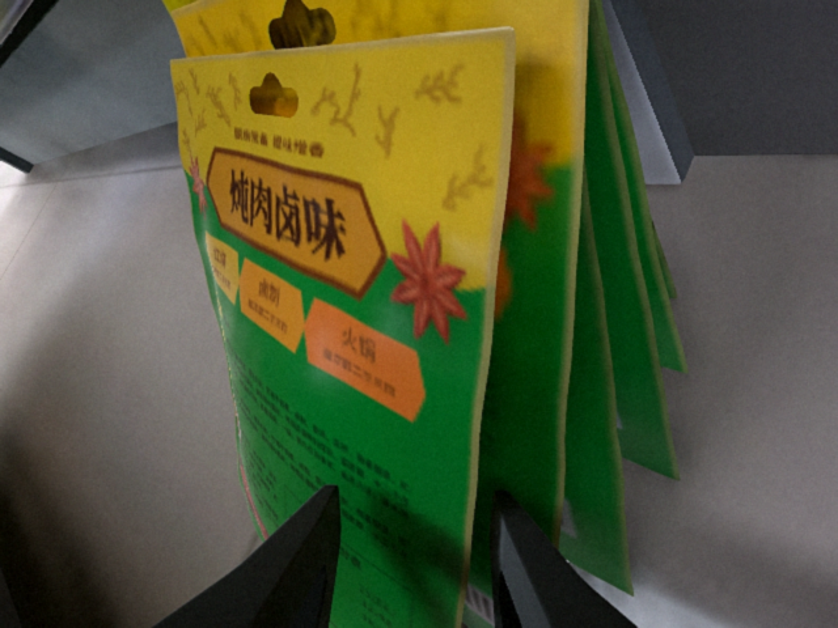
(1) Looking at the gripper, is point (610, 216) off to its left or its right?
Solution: Right
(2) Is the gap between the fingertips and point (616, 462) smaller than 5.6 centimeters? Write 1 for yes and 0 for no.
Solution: 1
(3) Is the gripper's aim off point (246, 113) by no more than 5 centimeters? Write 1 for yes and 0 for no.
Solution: 0
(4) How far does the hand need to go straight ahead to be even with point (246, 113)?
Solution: 4.6 centimeters
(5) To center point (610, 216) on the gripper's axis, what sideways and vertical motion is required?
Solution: Right by 3.5 centimeters and up by 5.9 centimeters
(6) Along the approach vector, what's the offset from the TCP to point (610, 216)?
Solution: 1.2 centimeters
